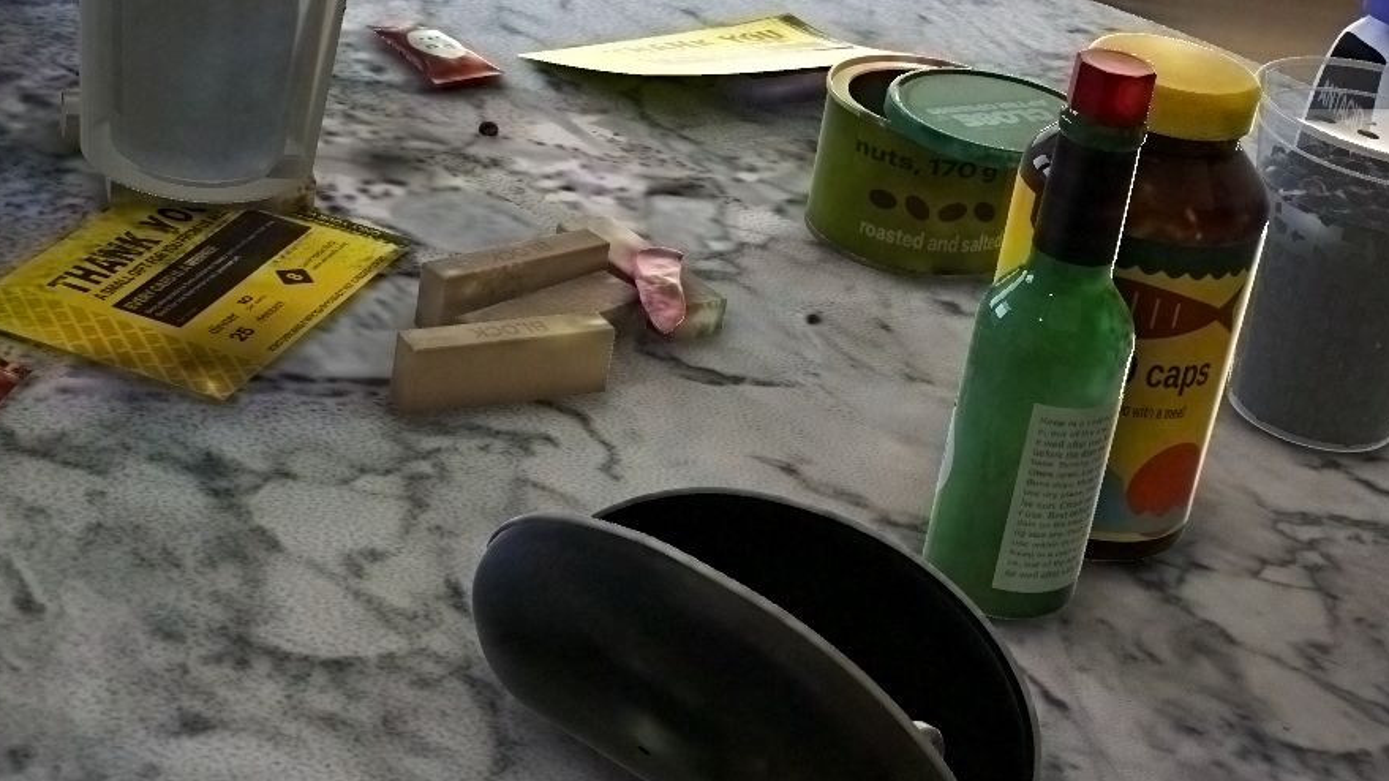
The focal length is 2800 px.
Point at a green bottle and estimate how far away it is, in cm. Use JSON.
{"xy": [1072, 388], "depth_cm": 82.9}
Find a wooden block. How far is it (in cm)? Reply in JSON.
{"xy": [438, 373], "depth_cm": 92.1}
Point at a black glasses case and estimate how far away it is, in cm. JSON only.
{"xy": [669, 672], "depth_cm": 69.6}
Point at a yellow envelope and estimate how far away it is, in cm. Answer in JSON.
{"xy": [155, 269], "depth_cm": 98.9}
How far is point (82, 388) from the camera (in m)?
0.906
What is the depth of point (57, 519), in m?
0.830
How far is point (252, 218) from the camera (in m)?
1.040
